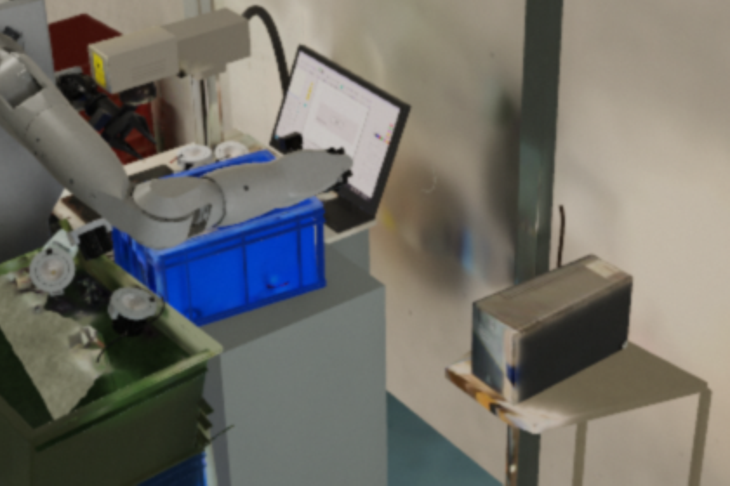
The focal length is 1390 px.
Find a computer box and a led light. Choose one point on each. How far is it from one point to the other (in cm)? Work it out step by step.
Computer box: at (525, 354), depth ≈ 276.5 cm
Led light: at (127, 315), depth ≈ 258.9 cm
Offset across the image ≈ 77.5 cm
Depth offset = 276.5 - 258.9 = 17.6 cm
Total distance = √(offset across the image² + depth offset²) = √(77.5² + 17.6²) = 79.5 cm
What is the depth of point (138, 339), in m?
2.64
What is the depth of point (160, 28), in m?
3.31
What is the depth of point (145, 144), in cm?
499.9
